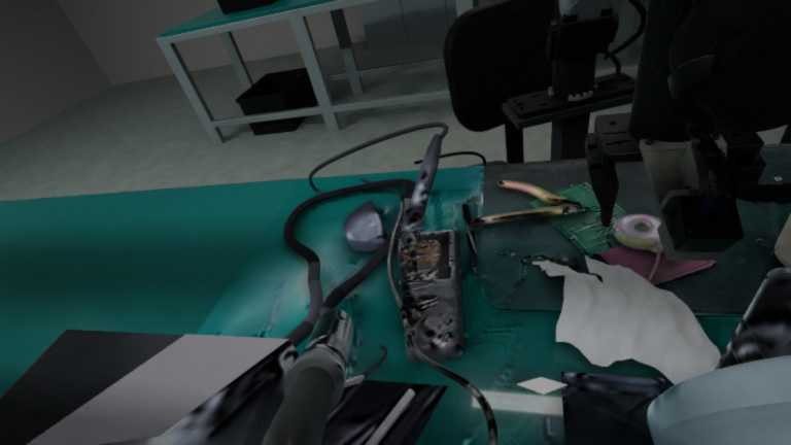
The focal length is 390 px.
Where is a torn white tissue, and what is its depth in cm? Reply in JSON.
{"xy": [626, 304], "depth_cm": 33.1}
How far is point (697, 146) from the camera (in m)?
0.256
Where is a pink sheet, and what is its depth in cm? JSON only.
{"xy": [623, 255], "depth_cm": 38.6}
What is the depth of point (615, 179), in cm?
32.2
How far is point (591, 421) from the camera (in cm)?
26.4
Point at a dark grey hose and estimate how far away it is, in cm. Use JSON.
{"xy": [320, 305], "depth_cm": 40.2}
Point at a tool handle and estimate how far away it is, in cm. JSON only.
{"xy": [323, 379], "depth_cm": 19.1}
